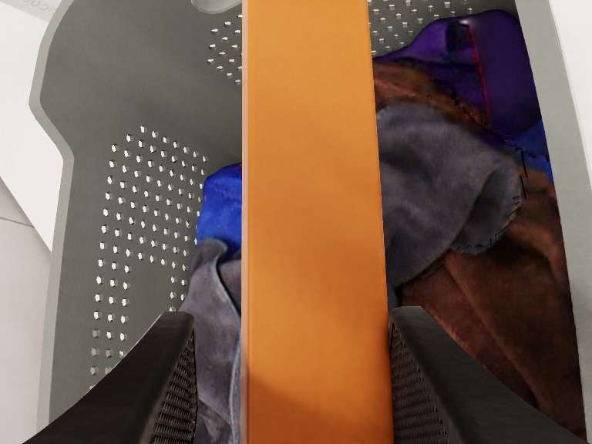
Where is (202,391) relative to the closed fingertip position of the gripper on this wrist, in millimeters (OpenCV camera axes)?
(-50, 68, 219)

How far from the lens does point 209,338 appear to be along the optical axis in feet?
1.146

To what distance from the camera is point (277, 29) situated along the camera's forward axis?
0.432 feet

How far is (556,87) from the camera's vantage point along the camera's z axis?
0.215m

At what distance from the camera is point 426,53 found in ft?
1.212

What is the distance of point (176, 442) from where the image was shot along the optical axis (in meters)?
0.103

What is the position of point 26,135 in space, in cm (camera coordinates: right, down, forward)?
(-29.7, -9.6, 68.7)

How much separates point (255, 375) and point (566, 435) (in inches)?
2.08

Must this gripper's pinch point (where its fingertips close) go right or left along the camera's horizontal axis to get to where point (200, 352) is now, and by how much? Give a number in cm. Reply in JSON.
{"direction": "left", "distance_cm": 5.3}

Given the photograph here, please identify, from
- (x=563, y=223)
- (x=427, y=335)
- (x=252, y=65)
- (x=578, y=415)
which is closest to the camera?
(x=427, y=335)

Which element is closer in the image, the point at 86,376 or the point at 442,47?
the point at 86,376

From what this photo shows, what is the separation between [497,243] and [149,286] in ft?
0.693

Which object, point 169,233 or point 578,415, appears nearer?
point 578,415

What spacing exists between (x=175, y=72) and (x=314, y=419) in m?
0.337

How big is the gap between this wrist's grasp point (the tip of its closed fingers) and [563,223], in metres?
0.122

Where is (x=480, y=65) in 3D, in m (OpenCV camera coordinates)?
(0.101, -0.085, 0.340)

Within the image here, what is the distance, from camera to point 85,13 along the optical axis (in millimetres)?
351

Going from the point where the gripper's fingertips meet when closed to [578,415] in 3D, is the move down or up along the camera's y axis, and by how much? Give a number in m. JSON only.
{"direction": "down", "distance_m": 0.060}

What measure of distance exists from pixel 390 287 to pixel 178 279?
0.526ft

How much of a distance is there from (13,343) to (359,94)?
47.6 cm

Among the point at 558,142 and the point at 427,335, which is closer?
the point at 427,335

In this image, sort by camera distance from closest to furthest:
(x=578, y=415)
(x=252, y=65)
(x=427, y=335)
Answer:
(x=427, y=335) → (x=252, y=65) → (x=578, y=415)

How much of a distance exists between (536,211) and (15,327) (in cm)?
43.6

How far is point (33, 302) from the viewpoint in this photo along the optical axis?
57.3 centimetres

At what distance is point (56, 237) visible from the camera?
34.5 cm

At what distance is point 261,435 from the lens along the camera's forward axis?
10.8 cm

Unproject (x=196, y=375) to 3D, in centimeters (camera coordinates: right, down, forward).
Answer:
(-1.9, 2.9, 11.9)
